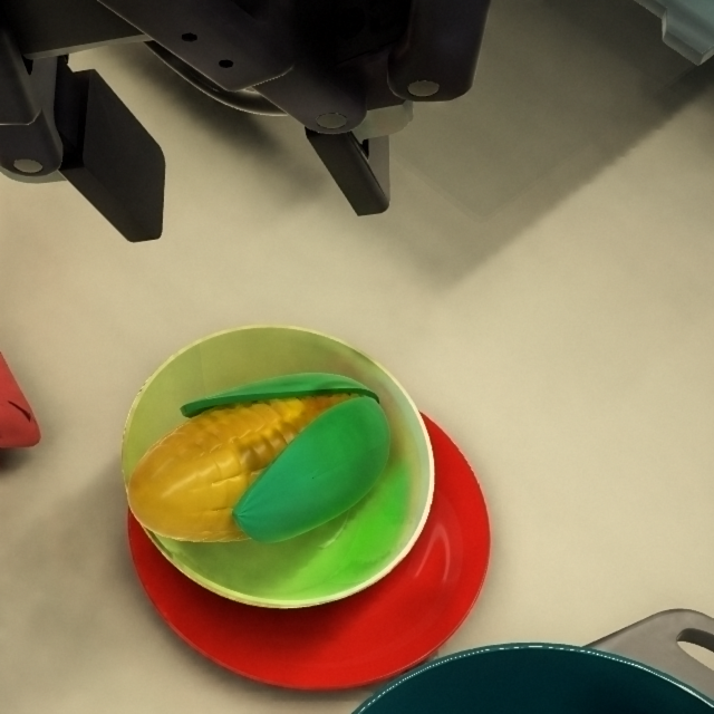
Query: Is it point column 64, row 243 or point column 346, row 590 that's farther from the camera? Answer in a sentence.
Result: That would be point column 64, row 243.
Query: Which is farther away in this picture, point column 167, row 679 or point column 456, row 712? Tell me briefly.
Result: point column 167, row 679
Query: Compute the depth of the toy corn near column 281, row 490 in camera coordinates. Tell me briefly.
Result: 0.341 m.
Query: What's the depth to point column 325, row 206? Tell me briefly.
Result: Depth: 0.481 m.
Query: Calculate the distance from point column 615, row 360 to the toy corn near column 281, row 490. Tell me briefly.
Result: Around 0.158 m.
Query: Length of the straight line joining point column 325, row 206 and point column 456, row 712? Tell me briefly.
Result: Around 0.209 m.
